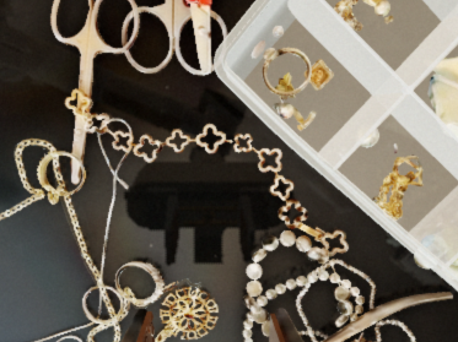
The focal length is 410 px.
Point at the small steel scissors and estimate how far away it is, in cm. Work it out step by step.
Location: (86, 36)
Edge pixels: (54, 3), (116, 53)
Size in pixels = √((116 - 54)² + (53 - 3)²) = 80 px
True size ≈ 3.5 cm
Depth = focal length × true size / size in pixels = 410 × 3.5 / 80 = 17.9 cm
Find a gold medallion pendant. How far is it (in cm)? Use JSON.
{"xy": [189, 311], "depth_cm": 23.1}
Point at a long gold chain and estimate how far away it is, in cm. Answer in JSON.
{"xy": [33, 197], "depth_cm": 21.4}
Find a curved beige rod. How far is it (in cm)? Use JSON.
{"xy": [398, 303], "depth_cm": 22.7}
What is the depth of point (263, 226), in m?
0.221
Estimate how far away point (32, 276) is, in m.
0.228
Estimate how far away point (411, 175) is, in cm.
21.0
